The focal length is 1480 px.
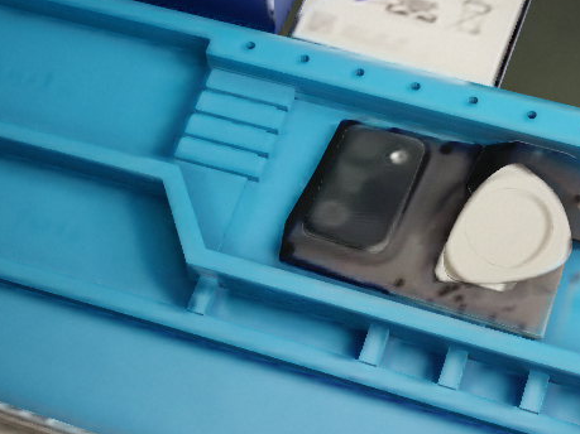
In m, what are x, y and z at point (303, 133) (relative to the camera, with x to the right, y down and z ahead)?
(0.004, -0.022, 0.387)

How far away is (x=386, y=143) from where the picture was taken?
378mm

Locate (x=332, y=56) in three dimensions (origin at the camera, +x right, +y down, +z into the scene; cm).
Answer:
(1.1, -4.2, 38.8)

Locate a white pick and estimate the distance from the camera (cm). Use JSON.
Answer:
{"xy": [530, 222], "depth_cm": 35.9}

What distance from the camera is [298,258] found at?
36.4 centimetres

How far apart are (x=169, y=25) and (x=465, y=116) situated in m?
0.084

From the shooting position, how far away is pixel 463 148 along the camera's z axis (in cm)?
37.7

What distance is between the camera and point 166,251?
37.1 centimetres

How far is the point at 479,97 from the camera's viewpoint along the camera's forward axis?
0.378 m

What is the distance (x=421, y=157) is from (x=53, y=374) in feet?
0.350

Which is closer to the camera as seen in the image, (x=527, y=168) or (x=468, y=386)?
(x=468, y=386)

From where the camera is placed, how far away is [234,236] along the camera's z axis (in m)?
0.372

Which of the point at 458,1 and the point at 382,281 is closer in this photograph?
the point at 382,281

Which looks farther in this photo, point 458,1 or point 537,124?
point 458,1

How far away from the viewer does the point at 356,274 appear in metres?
0.361

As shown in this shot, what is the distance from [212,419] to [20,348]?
52mm

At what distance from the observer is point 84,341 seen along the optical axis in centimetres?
36.0

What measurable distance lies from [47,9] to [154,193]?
67 mm
